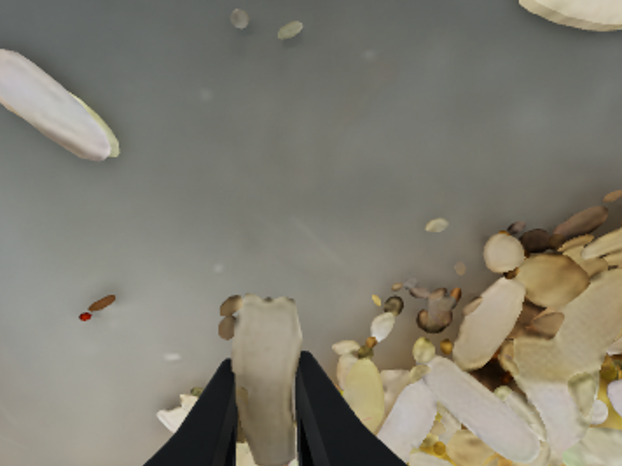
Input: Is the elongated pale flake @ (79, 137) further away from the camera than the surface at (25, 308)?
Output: No
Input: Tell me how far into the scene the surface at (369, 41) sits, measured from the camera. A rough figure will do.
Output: I'd estimate 13 centimetres.
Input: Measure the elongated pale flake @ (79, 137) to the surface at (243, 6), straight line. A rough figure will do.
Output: I'd say 6 centimetres.
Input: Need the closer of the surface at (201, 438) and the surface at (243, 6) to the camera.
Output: The surface at (201, 438), it seems.
